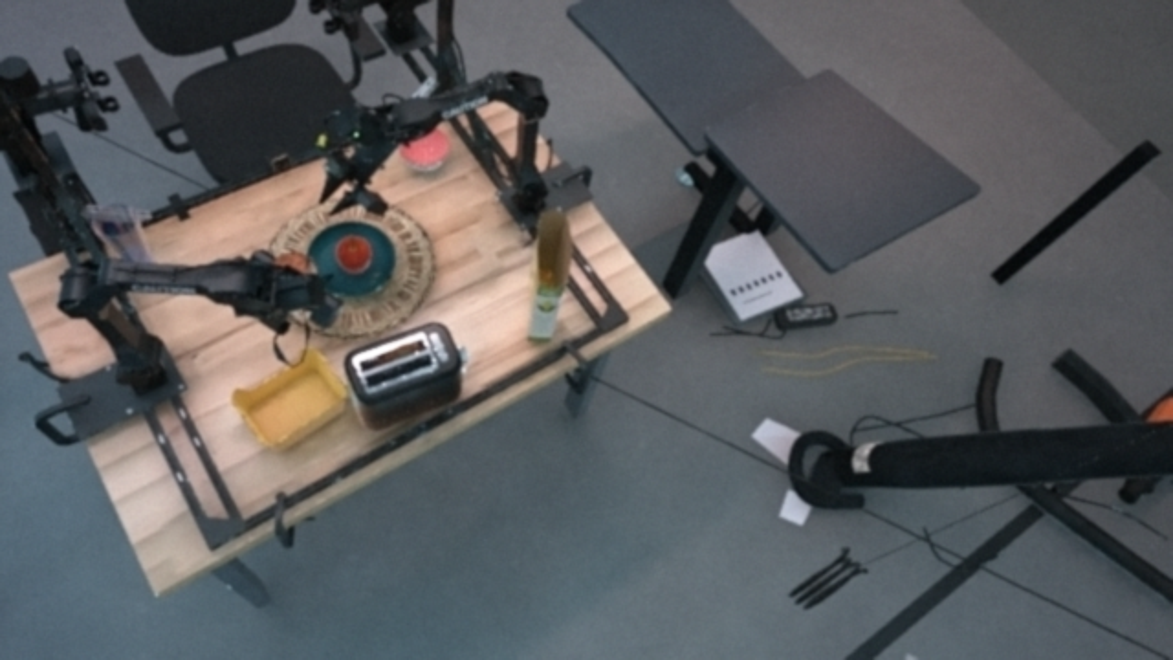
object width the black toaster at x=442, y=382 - 0.25 metres
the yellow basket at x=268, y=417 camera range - 1.69 metres
